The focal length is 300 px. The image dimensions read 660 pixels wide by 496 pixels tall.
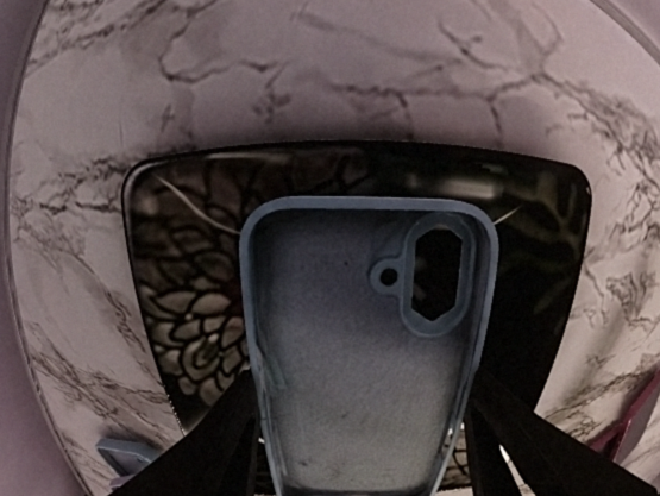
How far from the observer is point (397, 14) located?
0.100 metres

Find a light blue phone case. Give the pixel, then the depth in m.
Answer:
(322, 366), 0.101 m

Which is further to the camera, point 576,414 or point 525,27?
point 576,414

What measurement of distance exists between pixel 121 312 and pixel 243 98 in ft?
0.433

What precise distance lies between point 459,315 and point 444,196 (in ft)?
0.140

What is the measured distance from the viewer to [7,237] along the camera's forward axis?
0.484ft

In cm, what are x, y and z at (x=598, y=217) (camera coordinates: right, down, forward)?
(14.5, -1.6, 11.8)

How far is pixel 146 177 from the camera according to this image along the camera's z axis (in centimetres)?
9.7

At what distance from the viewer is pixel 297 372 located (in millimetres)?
102

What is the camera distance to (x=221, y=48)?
10.6cm

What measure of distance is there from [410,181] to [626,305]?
0.601ft

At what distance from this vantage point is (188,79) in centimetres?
11.0

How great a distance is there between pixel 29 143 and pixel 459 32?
9.90 inches

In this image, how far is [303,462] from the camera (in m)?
0.113

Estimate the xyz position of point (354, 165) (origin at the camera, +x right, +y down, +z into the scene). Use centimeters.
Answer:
(0.8, -2.7, 9.8)

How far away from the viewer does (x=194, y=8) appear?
10.0 cm

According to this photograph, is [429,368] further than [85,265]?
No

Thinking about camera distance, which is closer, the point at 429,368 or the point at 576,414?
the point at 429,368
